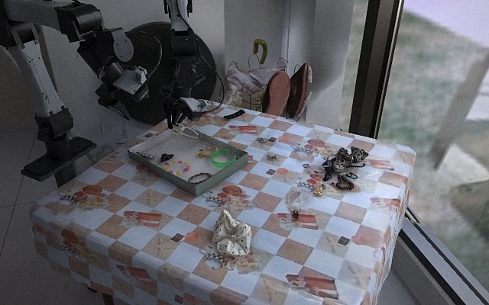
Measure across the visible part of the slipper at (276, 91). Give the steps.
Real size ≈ 9.9 cm
Edges: (265, 88), (288, 96)
Apparent size = √((288 − 265)² + (96 − 88)²) = 24 px
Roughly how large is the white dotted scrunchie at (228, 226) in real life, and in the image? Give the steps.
Real size ≈ 8.7 cm
Edges: (213, 231), (251, 235)
Apparent size = √((251 − 213)² + (235 − 231)²) = 38 px
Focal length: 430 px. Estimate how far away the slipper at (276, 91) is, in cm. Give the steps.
Depth = focal length × real size ÷ apparent size = 430 × 9.9 ÷ 24 = 177.4 cm
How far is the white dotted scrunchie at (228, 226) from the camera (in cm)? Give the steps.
Depth = focal length × real size ÷ apparent size = 430 × 8.7 ÷ 38 = 98.4 cm
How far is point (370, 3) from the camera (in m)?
1.601
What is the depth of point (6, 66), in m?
2.450
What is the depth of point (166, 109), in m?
1.314
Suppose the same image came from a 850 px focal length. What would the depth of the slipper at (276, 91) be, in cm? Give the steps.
Depth = focal length × real size ÷ apparent size = 850 × 9.9 ÷ 24 = 350.6 cm
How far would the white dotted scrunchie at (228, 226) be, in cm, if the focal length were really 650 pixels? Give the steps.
Depth = focal length × real size ÷ apparent size = 650 × 8.7 ÷ 38 = 148.8 cm
